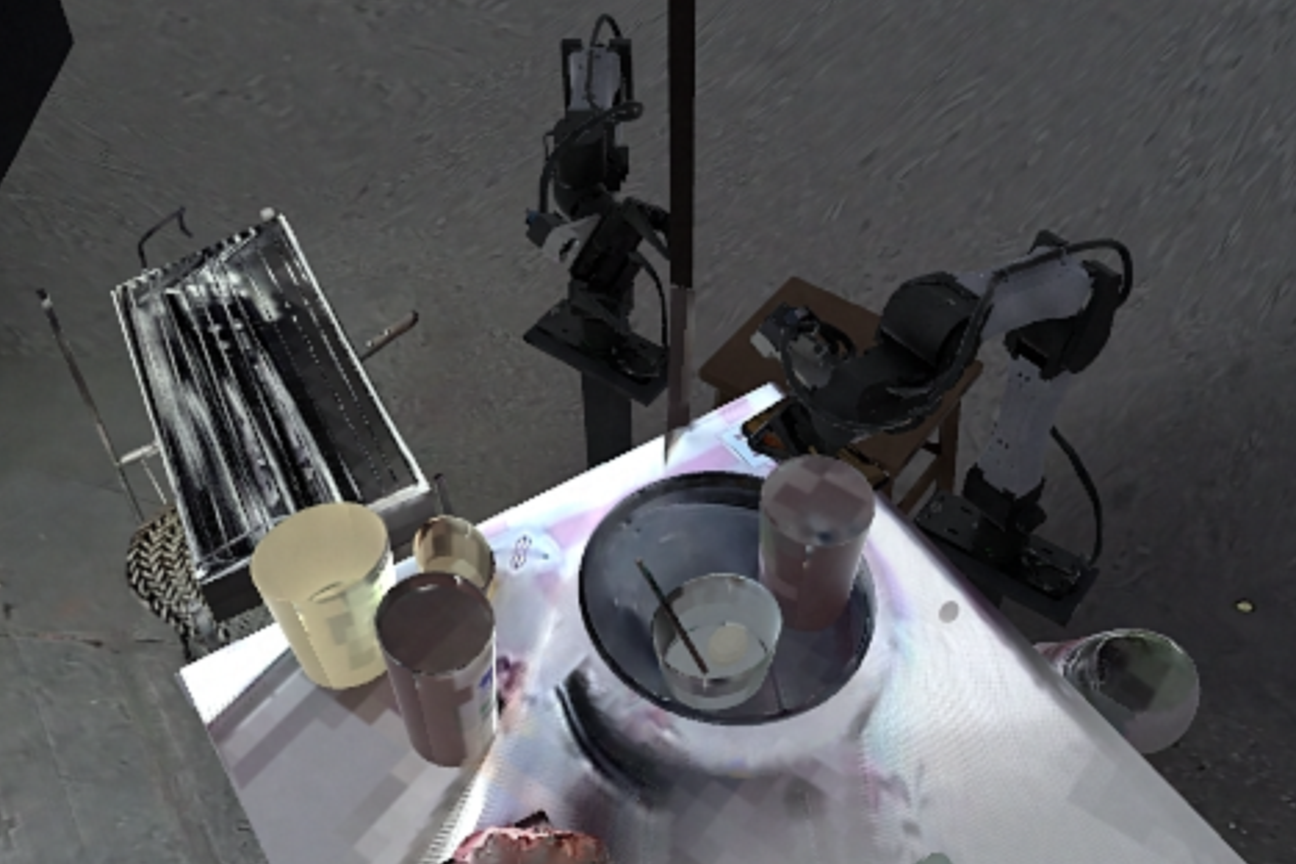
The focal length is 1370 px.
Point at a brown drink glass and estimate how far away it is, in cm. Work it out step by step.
Location: (438, 627)
Endpoints: (387, 668), (495, 668)
Span in the image = 495 - 387 = 108 px
True span ≈ 8.5 cm
Distance = focal length × true span / span in the image = 1370 × 8.5 / 108 = 107.8 cm
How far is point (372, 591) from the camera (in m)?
1.141
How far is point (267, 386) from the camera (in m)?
1.513
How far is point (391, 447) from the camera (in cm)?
144.9
